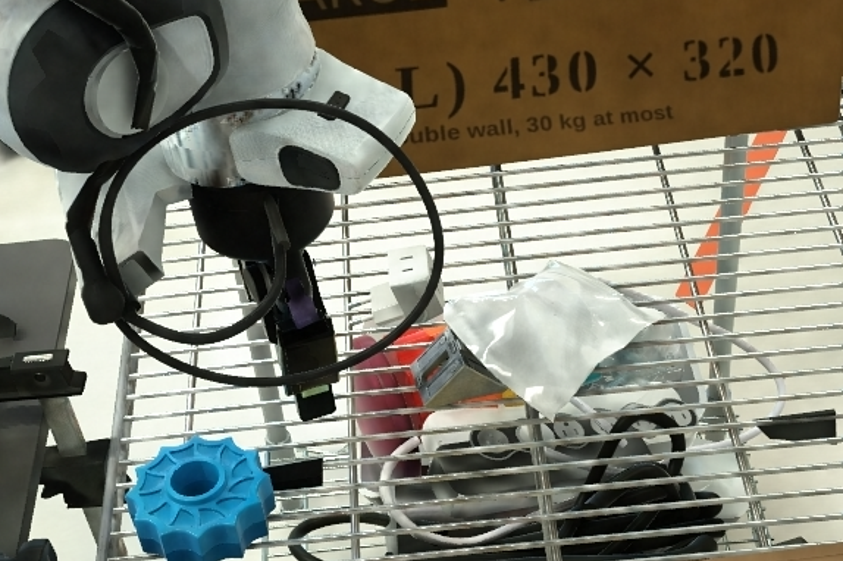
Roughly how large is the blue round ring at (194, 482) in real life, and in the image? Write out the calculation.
Physical span ≈ 8.2 cm
Opposite edges: (133, 526), (270, 477)
Span in pixels = √((270 - 133)² + (526 - 477)²) = 145 px
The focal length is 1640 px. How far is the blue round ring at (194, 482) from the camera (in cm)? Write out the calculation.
Distance = focal length × physical span / span in pixels = 1640 × 8.2 / 145 = 92.7 cm
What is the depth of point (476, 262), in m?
1.121
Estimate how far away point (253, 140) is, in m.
0.792
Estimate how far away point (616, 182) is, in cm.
232.8
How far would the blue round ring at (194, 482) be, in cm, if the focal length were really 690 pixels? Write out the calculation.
Distance = focal length × physical span / span in pixels = 690 × 8.2 / 145 = 39.0 cm
